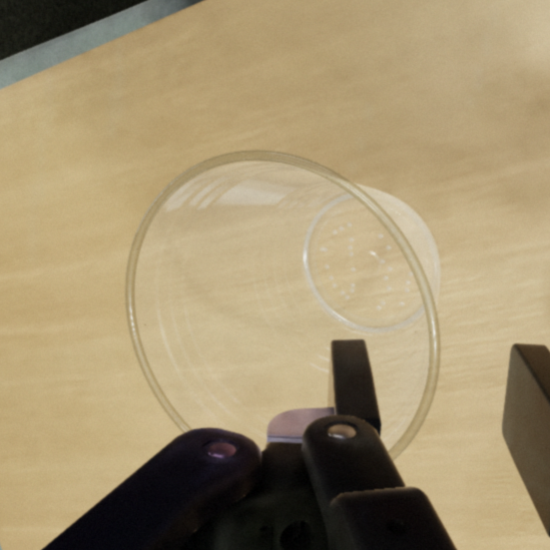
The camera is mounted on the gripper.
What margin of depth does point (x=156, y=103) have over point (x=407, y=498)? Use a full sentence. Along the optical axis, point (x=156, y=103) is offset behind point (x=407, y=498) by 209mm.
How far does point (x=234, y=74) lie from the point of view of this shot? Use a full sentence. Along the camera's viewing axis, point (x=234, y=74) is 290mm out.
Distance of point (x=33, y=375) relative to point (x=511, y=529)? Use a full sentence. A string stretched from point (x=511, y=529) to point (x=33, y=375) would measure 222mm.
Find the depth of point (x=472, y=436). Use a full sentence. From where the picture was taken, point (x=472, y=436) is about 282mm away.
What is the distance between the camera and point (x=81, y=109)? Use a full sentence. From the lens, point (x=81, y=109) is about 328mm away.
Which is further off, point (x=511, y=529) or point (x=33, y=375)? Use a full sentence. When point (x=511, y=529) and point (x=33, y=375) are compared by camera distance, the farther is point (x=33, y=375).
